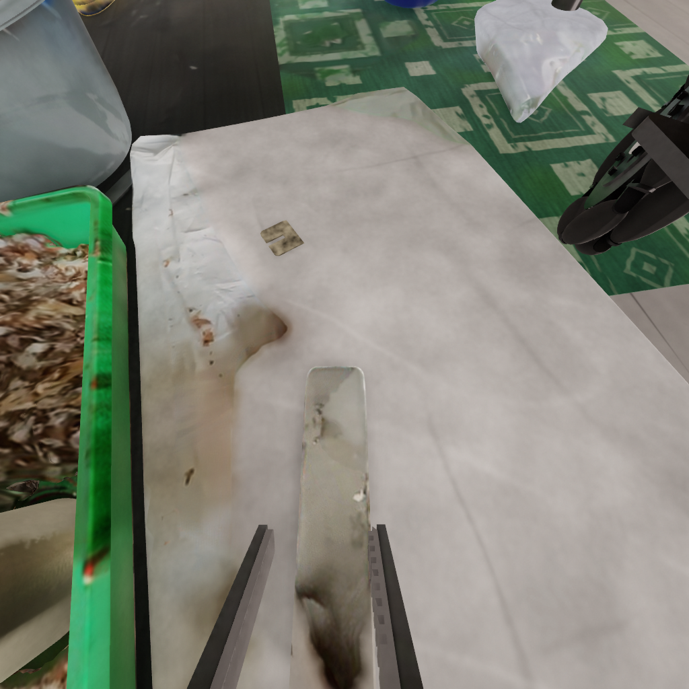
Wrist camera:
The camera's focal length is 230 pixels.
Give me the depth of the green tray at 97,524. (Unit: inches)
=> Its depth is about 5.4 inches.
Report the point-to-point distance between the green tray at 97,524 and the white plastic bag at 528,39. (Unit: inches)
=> That's roughly 31.3 inches.
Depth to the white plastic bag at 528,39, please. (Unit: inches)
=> 15.0 inches, roughly.
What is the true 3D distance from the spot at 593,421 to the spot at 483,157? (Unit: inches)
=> 14.5 inches or so.
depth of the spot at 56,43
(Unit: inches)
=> I'd say 8.9 inches.
